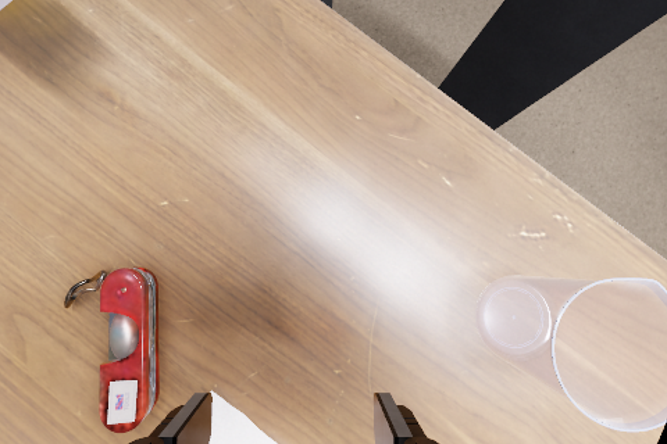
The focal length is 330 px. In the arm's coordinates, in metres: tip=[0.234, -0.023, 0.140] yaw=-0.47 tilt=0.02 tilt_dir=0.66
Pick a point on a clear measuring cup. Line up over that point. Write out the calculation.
Clear measuring cup: pixel (548, 321)
Where the gripper would land: (301, 343)
Error right in the picture ≈ 0.137 m
Error up in the picture ≈ 0.035 m
Picture right, in the arm's axes = (cos(yaw), sin(yaw)) = (cos(-0.47), sin(-0.47)) = (0.892, -0.453)
Picture up, in the arm's axes = (-sin(yaw), cos(yaw)) = (0.453, 0.892)
Move = error right · picture right + error up · picture up = 0.137 · (0.892, -0.453) + 0.035 · (0.453, 0.892) = (0.138, -0.031) m
Goal = tip + move = (0.234, -0.023) + (0.138, -0.031) = (0.372, -0.054) m
Length of the move = √(0.138² + (-0.031)²) = 0.141 m
Lined up before the move (within 0.02 m)? 0.141 ≥ 0.02, so no
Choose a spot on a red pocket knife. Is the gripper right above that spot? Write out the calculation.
Red pocket knife: pixel (127, 357)
Where the gripper would land: (301, 343)
Error right in the picture ≈ -0.123 m
Error up in the picture ≈ -0.003 m
Picture right, in the arm's axes = (cos(yaw), sin(yaw)) = (cos(-0.47), sin(-0.47)) = (0.892, -0.453)
Picture up, in the arm's axes = (-sin(yaw), cos(yaw)) = (0.453, 0.892)
Move = error right · picture right + error up · picture up = -0.123 · (0.892, -0.453) + (-0.003) · (0.453, 0.892) = (-0.111, 0.053) m
Goal = tip + move = (0.234, -0.023) + (-0.111, 0.053) = (0.123, 0.030) m
Length of the move = √((-0.111)² + 0.053²) = 0.123 m
Lined up (within 0.02 m)? 0.123 ≥ 0.02, so no
